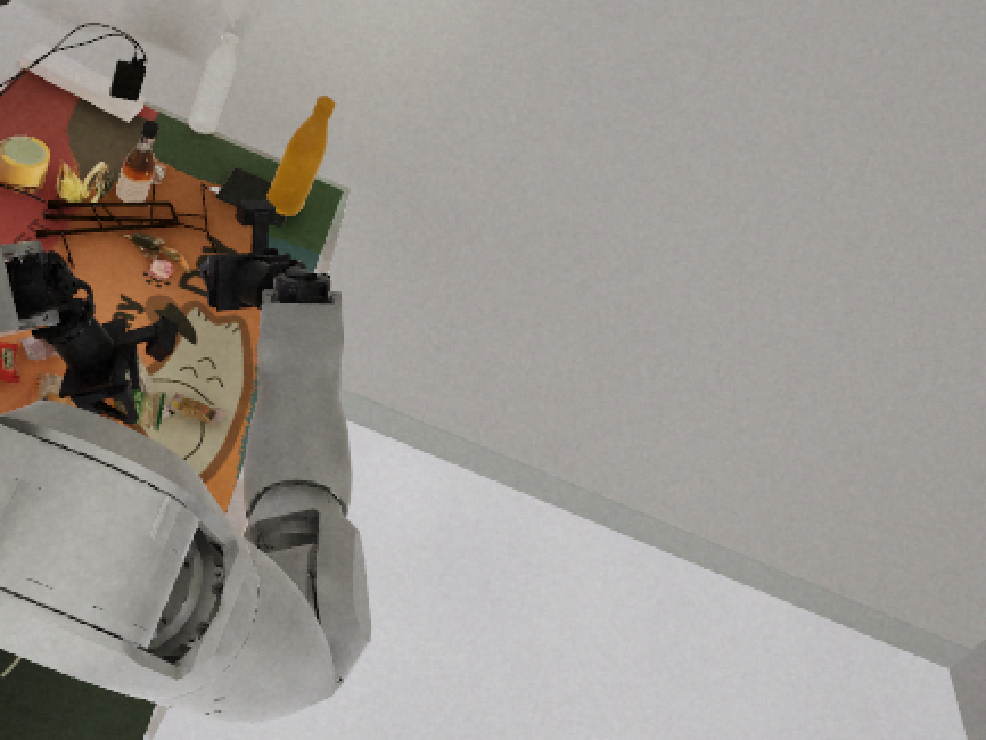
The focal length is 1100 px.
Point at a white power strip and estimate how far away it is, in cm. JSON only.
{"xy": [69, 78], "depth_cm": 184.0}
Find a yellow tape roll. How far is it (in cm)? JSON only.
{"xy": [28, 174], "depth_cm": 161.9}
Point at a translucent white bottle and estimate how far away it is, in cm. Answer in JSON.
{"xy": [206, 121], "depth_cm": 188.0}
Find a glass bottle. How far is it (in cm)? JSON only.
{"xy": [137, 183], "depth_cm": 168.1}
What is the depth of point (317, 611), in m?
0.890
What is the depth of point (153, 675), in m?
0.561
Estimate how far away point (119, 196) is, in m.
1.706
